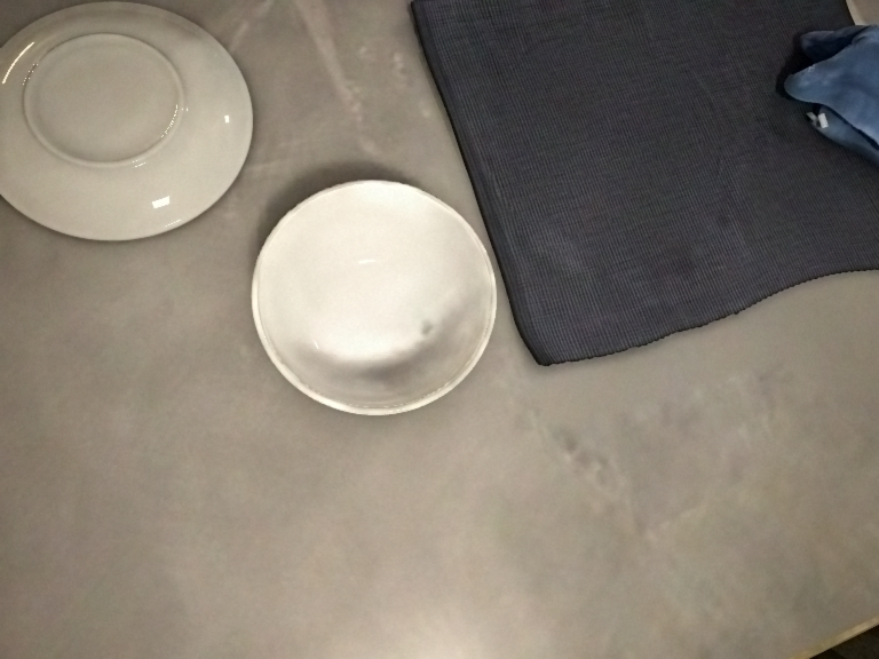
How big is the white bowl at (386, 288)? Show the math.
True size ≈ 15.3 cm
Opposite edges: (251, 297), (496, 297)
Size in pixels = 496 - 251 = 245 px
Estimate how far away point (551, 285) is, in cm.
47.5
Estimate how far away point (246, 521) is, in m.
0.410
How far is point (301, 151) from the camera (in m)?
0.471
